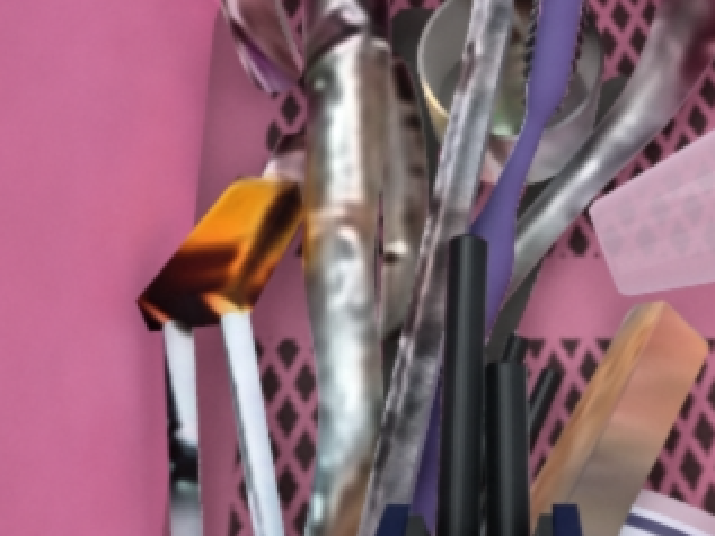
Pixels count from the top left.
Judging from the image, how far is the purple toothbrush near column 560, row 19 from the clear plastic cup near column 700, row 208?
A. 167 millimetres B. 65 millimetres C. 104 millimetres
B
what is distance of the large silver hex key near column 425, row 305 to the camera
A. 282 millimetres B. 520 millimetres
A
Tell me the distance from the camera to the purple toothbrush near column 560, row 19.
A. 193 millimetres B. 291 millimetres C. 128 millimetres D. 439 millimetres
B
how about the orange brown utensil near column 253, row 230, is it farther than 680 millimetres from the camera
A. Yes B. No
B
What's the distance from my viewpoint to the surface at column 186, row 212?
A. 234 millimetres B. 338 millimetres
B
